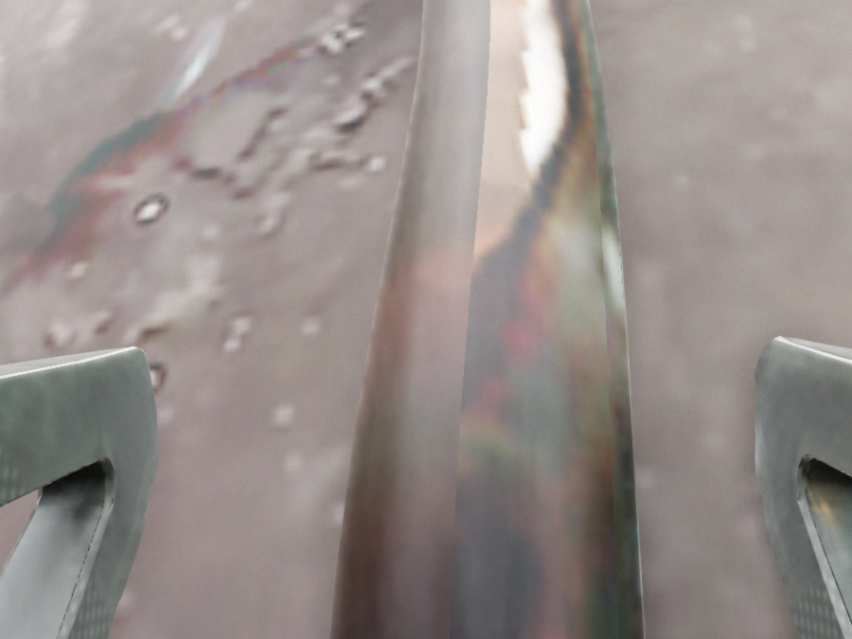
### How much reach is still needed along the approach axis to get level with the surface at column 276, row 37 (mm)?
114 mm ahead.

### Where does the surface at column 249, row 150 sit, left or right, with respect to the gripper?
Looks like left.

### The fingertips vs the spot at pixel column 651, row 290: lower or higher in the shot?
In the shot, the fingertips appear lower than the spot at pixel column 651, row 290.

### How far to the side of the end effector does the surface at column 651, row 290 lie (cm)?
About 3.1 cm to the right, I think.

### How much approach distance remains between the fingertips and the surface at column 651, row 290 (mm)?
Roughly 41 mm.

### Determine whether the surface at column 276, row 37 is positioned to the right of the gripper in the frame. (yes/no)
No.

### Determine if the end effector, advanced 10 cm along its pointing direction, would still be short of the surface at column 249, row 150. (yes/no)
No.

